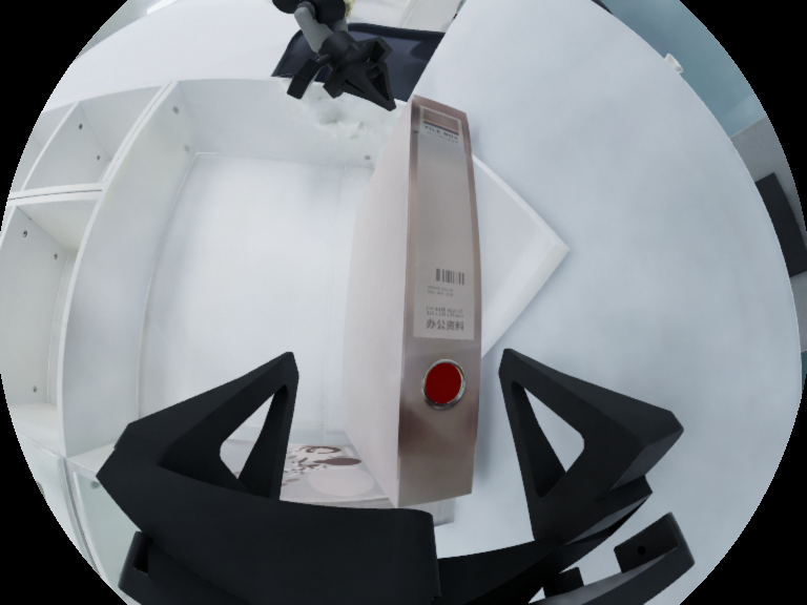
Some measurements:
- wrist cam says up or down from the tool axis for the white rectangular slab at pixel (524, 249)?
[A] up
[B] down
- A
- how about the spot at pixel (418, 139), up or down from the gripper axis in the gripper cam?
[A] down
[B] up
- B
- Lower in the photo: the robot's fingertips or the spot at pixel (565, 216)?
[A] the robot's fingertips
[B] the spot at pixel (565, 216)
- A
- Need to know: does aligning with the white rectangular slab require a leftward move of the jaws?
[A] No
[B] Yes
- A
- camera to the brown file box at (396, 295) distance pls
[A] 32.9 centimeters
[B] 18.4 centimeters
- B
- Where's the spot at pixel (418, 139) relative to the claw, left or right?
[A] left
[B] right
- B
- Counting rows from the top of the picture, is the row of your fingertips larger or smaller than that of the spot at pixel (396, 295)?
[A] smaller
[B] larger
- B
